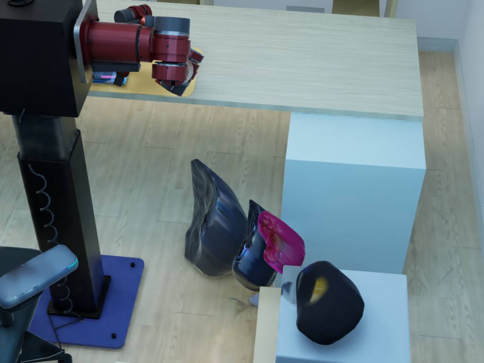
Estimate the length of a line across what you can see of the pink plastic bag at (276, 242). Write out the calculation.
Physical size ≈ 13.6 cm
Endpoints: (263, 256), (292, 228)
Apparent size = √((292 − 263)² + (256 − 228)²) = 40 px
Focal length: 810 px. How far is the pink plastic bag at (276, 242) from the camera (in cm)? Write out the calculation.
Distance from the camera = focal length × physical size ÷ apparent size = 810 × 13.6 ÷ 40 = 275.4 cm
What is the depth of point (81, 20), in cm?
213.6
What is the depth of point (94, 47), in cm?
218.5
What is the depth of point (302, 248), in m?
2.569
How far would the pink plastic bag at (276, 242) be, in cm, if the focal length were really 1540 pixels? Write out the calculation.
Distance from the camera = focal length × physical size ÷ apparent size = 1540 × 13.6 ÷ 40 = 523.6 cm
